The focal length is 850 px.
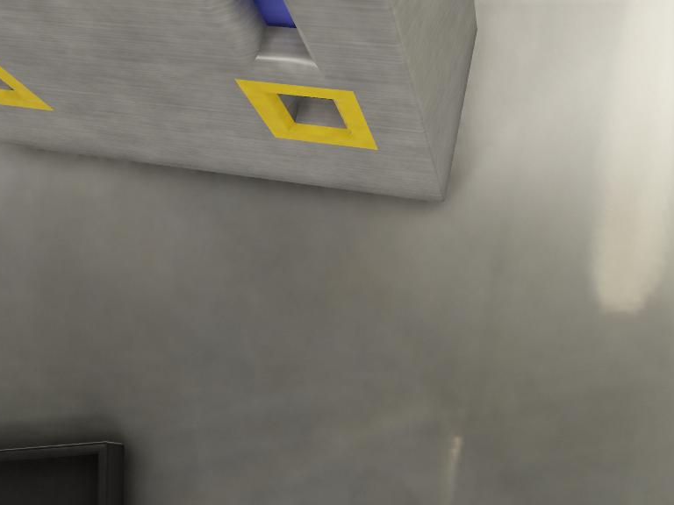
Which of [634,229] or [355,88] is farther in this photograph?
[634,229]

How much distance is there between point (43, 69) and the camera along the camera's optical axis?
24.4 cm

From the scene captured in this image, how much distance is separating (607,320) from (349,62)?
12.3 cm

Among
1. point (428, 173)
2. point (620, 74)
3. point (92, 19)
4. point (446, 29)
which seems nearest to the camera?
point (92, 19)

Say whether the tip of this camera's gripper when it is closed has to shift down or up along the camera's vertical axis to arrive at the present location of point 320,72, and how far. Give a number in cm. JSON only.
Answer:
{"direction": "up", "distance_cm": 5.9}

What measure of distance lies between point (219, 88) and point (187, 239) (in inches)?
3.32

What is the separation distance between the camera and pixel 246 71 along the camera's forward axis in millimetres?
215

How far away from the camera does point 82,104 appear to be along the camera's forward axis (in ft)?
0.870

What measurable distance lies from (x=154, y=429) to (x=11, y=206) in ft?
0.341

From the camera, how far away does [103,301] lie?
0.990 feet

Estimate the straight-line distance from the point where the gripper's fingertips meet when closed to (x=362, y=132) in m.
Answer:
0.165

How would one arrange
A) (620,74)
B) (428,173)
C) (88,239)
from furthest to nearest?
(88,239) > (620,74) > (428,173)

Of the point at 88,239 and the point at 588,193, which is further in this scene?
the point at 88,239

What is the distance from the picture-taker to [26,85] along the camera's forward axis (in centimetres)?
25.9

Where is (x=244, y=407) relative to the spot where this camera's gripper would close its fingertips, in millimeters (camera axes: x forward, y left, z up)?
(199, 28, -36)

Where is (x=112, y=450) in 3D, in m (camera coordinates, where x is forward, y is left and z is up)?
(0.275, 0.072, -0.064)

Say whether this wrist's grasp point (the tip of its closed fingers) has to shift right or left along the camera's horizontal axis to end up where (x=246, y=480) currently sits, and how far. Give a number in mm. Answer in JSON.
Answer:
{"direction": "left", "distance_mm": 26}

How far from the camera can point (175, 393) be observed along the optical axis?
287 mm

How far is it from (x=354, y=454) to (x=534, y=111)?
0.129m

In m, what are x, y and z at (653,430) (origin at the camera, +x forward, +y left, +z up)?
(0.252, -0.094, -0.053)

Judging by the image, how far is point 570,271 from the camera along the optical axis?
0.885 feet

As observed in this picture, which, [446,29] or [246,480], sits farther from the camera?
[246,480]

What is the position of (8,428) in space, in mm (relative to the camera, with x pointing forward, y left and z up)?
(296, 113, -61)

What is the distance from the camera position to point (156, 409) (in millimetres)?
286

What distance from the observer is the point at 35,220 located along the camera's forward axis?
317mm

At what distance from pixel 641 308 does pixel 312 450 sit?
0.369 ft

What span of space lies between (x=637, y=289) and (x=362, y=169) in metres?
0.094
